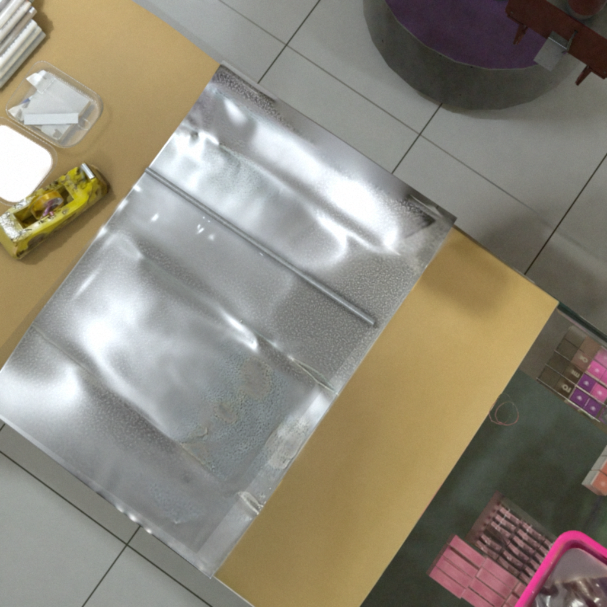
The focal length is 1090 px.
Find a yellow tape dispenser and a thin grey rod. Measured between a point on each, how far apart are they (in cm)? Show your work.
Yellow tape dispenser: at (45, 208), depth: about 161.0 cm
Thin grey rod: at (315, 283), depth: about 163.0 cm
Offset across the image: about 41.4 cm
Depth offset = 163.0 - 161.0 = 2.0 cm
Straight-line distance = sqrt(offset across the image^2 + depth offset^2) = sqrt(41.4^2 + 2.0^2) = 41.4 cm
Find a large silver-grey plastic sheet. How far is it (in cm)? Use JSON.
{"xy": [280, 172], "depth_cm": 166.7}
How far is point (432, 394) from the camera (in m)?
1.62
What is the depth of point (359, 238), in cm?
165.0
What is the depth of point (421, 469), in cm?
160.0
